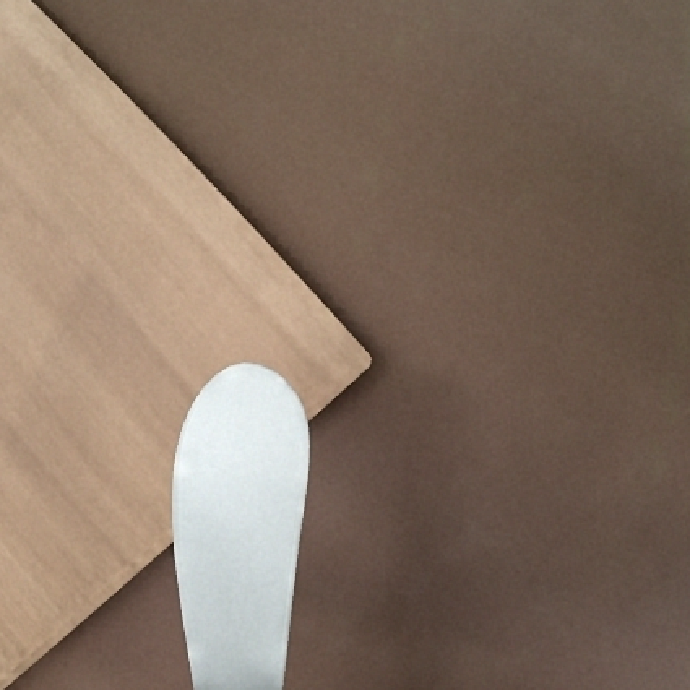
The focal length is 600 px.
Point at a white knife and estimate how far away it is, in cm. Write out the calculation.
Location: (219, 591)
Opposite edges: (180, 605), (290, 614)
Size in the image = sqrt((290 - 180)^2 + (614 - 605)^2) = 110 px
Actual size: about 2.2 cm
Depth = focal length * actual size / size in the image = 600 * 2.2 / 110 = 12.0 cm
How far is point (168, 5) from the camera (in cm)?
21.0
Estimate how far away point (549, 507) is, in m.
0.218
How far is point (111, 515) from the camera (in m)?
0.203
